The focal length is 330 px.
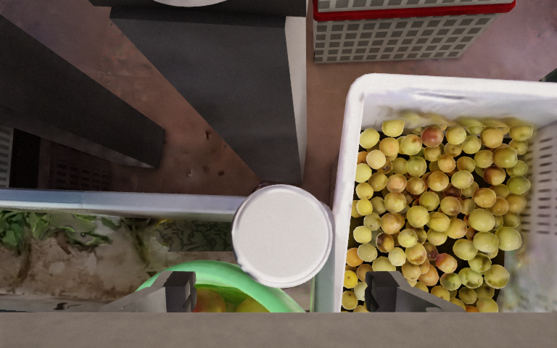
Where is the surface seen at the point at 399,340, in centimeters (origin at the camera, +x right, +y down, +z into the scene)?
(3.3, 4.5, 8.8)

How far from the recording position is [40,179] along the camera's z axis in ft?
2.738

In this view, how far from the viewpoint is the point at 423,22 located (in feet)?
3.031

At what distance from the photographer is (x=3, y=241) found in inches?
16.17

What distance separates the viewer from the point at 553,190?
1.695 feet

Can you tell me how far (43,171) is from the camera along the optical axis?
2.756ft

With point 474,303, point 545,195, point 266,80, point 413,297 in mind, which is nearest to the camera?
point 413,297

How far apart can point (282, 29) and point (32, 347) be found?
0.233m

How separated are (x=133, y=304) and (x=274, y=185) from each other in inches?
4.43

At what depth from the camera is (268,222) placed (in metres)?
0.204

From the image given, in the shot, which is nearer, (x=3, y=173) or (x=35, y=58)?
(x=35, y=58)

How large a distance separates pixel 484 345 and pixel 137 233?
0.395 metres

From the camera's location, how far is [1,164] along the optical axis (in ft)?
2.678

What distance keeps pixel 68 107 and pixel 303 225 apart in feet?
2.308

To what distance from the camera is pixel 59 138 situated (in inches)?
31.56

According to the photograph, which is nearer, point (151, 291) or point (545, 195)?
point (151, 291)

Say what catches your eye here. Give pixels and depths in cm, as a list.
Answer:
- leaf (77,222): 41.0 cm

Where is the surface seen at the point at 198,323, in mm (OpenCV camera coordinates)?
(-23, 43, 95)
